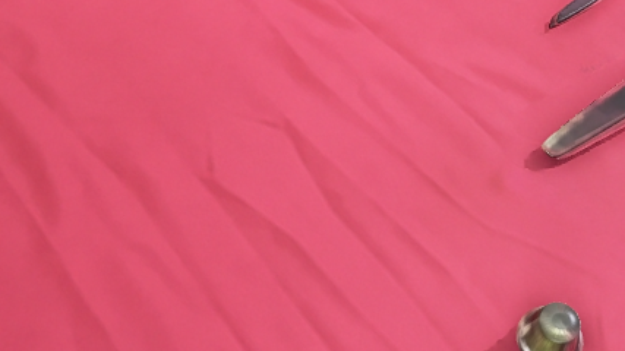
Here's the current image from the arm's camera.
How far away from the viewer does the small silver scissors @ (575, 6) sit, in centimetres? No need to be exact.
27 cm

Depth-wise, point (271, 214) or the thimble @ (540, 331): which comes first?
The thimble @ (540, 331)

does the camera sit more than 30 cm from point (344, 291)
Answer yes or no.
No

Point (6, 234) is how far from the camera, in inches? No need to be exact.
10 in

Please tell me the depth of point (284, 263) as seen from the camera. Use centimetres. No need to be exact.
23 cm

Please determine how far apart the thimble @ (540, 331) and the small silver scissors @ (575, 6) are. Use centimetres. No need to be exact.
14 cm

